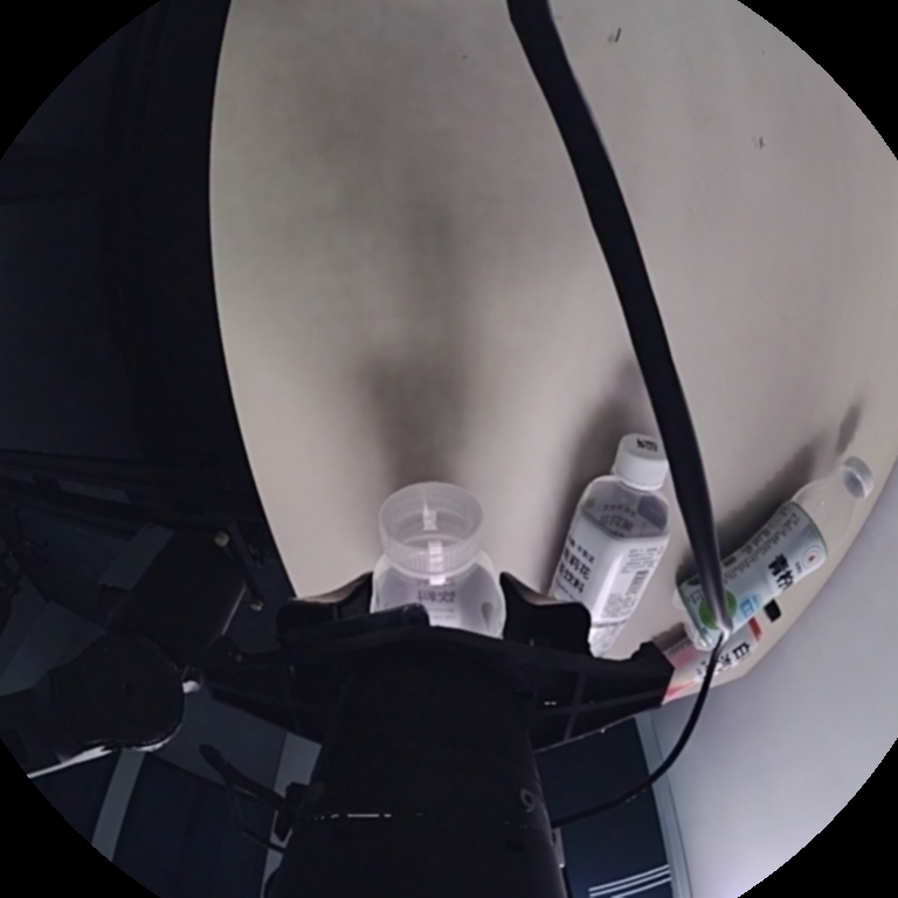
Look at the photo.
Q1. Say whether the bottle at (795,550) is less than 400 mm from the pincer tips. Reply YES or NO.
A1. YES.

